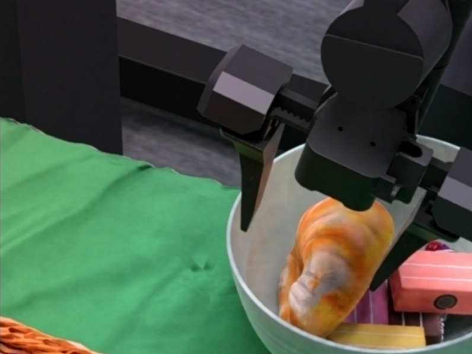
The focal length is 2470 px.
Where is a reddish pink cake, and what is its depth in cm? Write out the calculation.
Location: (458, 274)
Endpoints: (441, 312), (444, 243)
Apparent size = sqrt((444 - 441)^2 + (312 - 243)^2) = 69 px
Real size: about 4.7 cm
Depth = focal length * real size / apparent size = 2470 * 4.7 / 69 = 168.2 cm
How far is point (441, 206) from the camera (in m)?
1.414
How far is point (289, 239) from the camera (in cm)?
163.5
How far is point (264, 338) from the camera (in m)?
1.545
